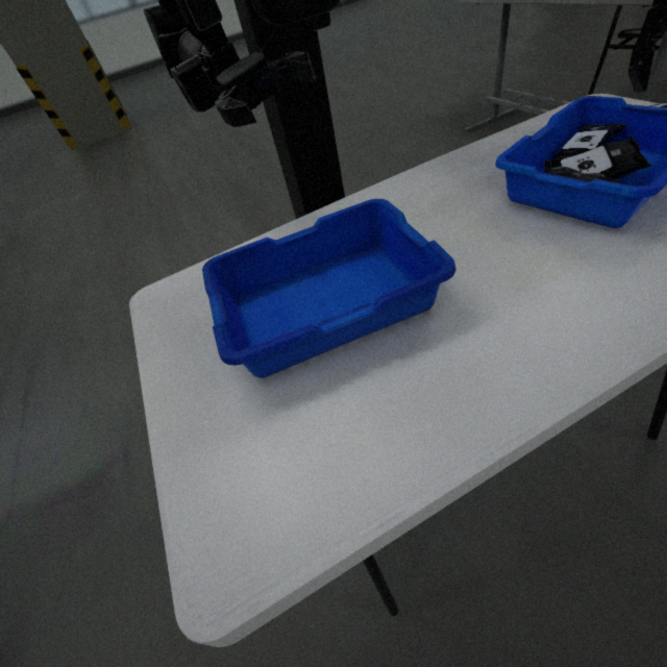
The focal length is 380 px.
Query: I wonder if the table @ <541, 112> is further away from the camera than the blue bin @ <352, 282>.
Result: yes
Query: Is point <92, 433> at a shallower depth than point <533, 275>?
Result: no
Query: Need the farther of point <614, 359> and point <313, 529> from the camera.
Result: point <614, 359>
